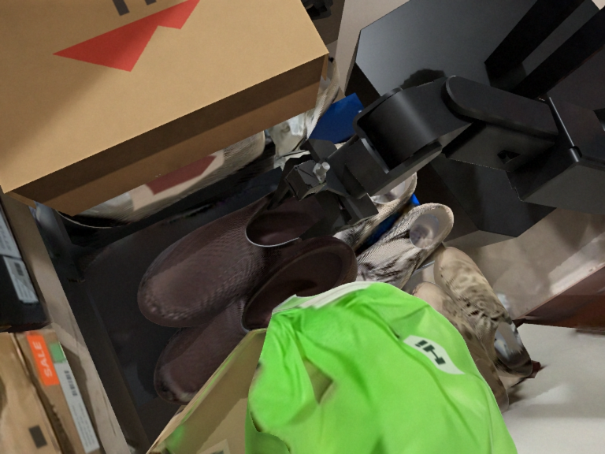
Is the sneakers @ (x=419, y=234) in excess of 150cm from the lens?
=> no
Guess how far the point at (x=552, y=59) is from the lens. Reply in plain English.
=> I'd say 85.2cm.
Check whether the point at (x=74, y=69) lies at a greater depth than the point at (x=154, y=178).
=> no
How far is the point at (x=426, y=37) from the sneakers @ (x=419, y=234)? Reply in plain English.
=> Just about 54.7cm.
Identify the one closer to the camera: the point at (x=443, y=297) or the point at (x=198, y=97). Reply in plain English.
=> The point at (x=198, y=97), I think.
Where along the depth axis is the point at (x=473, y=233), counting from the camera? Reply in plain English.
=> The camera is 99.2cm from the point at (x=473, y=233).
Compute the depth of the point at (x=426, y=37) in camera coordinates. Reply in plain English.
=> Close to 102.2cm.
